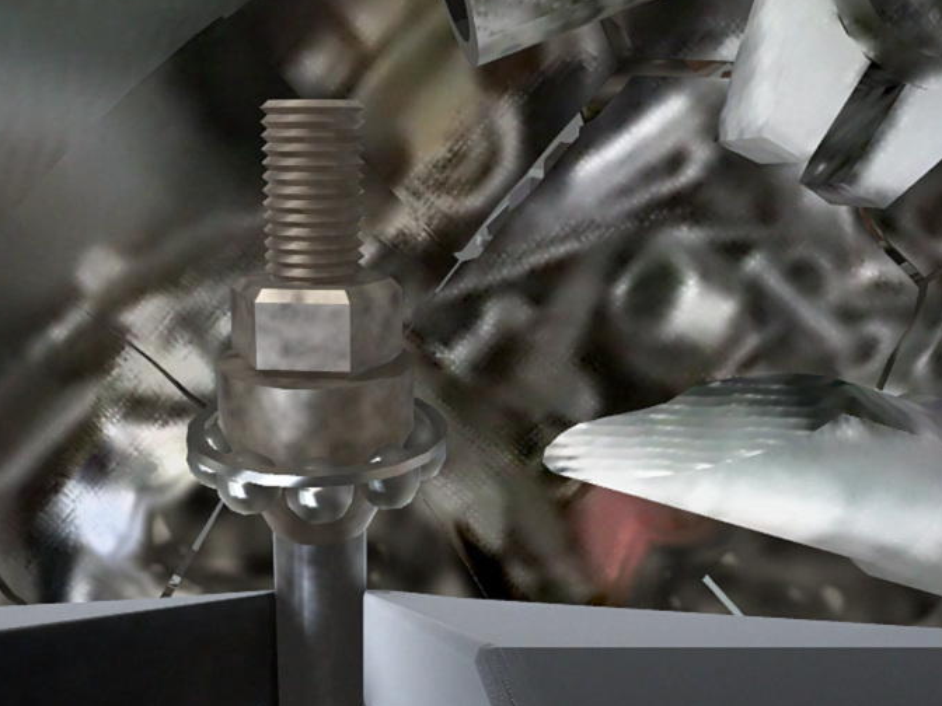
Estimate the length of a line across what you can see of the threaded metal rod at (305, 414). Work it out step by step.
Real size ≈ 2.1 cm
Edges: (217, 394), (445, 446)
Apparent size = √((445 − 217)² + (446 − 394)²) = 234 px
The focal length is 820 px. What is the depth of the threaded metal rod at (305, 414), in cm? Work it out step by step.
Depth = focal length × real size ÷ apparent size = 820 × 2.1 ÷ 234 = 7.4 cm
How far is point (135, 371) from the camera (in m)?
0.113
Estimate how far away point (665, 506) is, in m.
0.118
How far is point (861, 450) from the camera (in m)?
0.095
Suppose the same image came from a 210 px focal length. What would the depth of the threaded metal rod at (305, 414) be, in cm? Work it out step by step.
Depth = focal length × real size ÷ apparent size = 210 × 2.1 ÷ 234 = 1.9 cm
